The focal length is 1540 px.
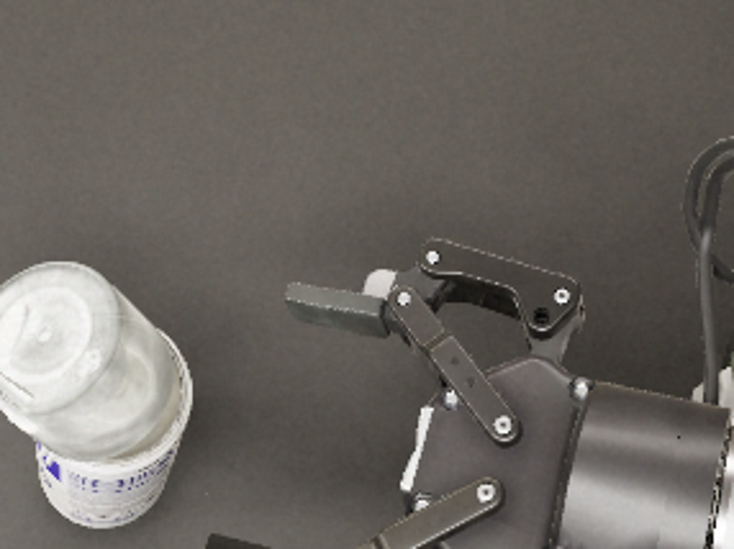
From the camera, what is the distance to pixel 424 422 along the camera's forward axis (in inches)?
20.68

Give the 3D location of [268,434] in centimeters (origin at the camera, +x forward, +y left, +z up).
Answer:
(76.2, 4.8, -7.8)

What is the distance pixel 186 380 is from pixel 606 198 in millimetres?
320

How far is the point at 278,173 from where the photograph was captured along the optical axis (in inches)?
31.51

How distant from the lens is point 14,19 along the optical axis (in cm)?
79.9

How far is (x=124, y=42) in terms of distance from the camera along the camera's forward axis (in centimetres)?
80.6

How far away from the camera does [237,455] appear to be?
756 mm

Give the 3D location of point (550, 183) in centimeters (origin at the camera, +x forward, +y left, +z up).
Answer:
(82.6, -9.9, 4.9)

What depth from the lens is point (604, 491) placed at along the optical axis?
47.9cm

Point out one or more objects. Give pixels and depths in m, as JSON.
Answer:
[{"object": "translucent cylinder", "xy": [103, 396], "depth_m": 0.540}, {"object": "white spray can", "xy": [134, 483], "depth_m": 0.620}]

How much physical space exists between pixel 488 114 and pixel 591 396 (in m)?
0.35

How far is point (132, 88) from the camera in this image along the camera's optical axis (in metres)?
0.80

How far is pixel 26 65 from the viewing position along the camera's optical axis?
793mm
